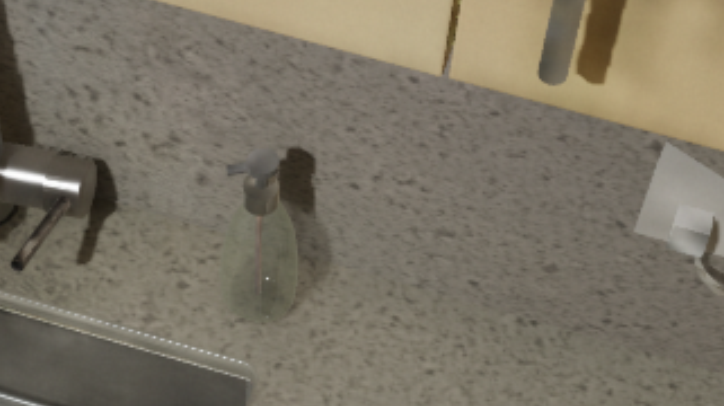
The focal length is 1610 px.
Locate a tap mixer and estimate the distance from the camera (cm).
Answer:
(73, 179), 128.0 cm

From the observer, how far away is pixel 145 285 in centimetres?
131.4

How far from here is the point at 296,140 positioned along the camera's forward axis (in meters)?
1.228

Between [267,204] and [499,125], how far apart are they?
0.598 feet

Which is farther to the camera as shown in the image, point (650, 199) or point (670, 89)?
point (650, 199)

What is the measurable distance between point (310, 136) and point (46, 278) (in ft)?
0.848

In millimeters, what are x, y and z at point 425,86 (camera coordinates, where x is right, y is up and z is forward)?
(45, 82, 1138)

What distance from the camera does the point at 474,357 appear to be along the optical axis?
129.4 cm

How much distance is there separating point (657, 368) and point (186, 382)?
38.1 cm

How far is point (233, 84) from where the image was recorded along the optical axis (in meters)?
1.198

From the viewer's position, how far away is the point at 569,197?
1.186 meters

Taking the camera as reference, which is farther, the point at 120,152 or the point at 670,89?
the point at 120,152

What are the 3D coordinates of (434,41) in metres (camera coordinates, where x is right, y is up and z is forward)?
(0.030, 0.067, 0.673)

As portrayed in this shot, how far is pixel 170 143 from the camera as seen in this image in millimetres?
1277

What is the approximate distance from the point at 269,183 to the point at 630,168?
0.867 ft

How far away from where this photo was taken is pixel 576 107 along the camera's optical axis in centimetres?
67.8

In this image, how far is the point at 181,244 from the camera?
4.399 feet
